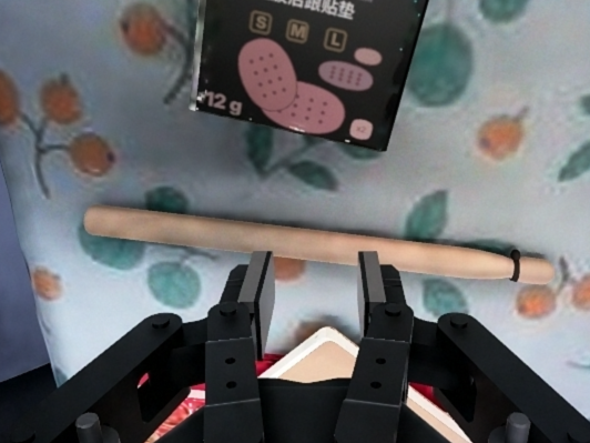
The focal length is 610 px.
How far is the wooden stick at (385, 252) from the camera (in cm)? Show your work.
True size ≈ 23.2 cm
Edge pixels: (84, 220), (554, 270)
Size in pixels = √((554 − 84)² + (270 − 220)²) = 473 px
Distance from the camera = focal length × true size / size in pixels = 610 × 23.2 / 473 = 29.9 cm
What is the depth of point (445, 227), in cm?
30.6
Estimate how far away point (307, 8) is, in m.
0.205
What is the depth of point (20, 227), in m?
0.323
